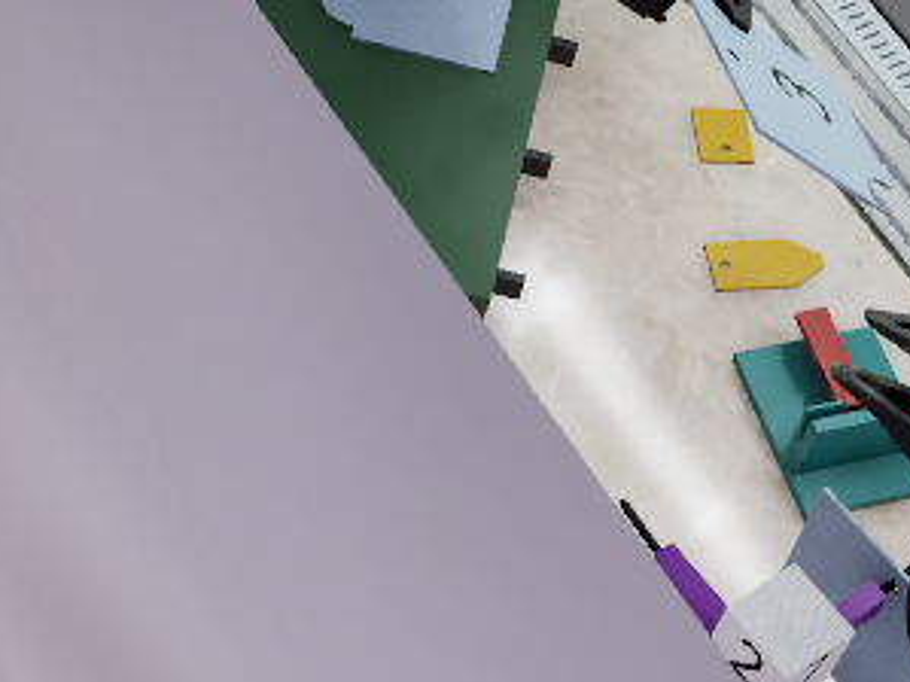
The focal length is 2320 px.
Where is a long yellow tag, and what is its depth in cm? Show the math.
Pixel: (756, 266)
Endpoints: (709, 267), (821, 261)
Apparent size = sqrt((821 - 709)^2 + (267 - 261)^2) = 112 px
Actual size ≈ 8.6 cm
Distance = focal length * actual size / apparent size = 2320 * 8.6 / 112 = 178.1 cm
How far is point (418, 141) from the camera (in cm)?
157.7
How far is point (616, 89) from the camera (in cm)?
175.7
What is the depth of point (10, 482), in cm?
108.9
